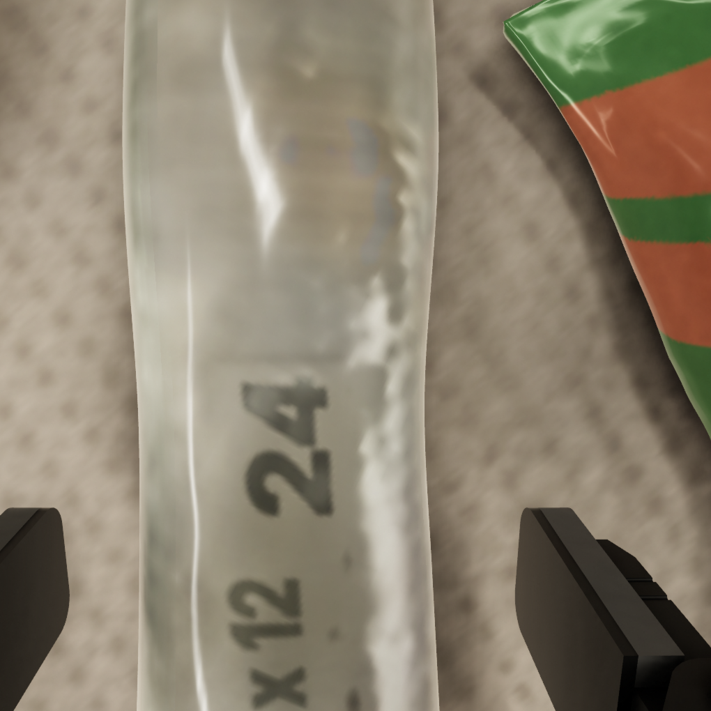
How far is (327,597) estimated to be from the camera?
3.54 inches

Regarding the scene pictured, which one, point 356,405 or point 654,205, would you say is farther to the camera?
point 654,205

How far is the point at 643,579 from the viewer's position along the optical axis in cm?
9.4

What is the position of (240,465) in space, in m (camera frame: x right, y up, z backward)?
(-0.015, -0.015, -0.087)

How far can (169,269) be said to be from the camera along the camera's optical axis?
0.09m

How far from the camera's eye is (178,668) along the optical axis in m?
0.09

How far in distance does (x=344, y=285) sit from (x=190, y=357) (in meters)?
0.02

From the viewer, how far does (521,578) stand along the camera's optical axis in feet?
0.36

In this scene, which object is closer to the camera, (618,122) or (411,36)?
(411,36)

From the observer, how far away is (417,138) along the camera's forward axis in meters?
0.10

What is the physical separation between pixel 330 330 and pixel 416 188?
0.02 m

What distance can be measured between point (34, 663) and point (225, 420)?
0.05m

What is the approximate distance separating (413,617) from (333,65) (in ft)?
0.26

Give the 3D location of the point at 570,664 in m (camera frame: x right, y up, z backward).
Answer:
(0.028, -0.040, -0.088)

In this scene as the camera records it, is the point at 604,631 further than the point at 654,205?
No

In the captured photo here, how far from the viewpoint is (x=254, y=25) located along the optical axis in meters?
0.09

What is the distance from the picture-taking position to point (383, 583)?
3.66 inches

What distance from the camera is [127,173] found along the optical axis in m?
0.09

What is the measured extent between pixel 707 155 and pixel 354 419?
0.262ft

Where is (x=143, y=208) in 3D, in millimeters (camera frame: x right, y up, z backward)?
(-29, 20, -87)
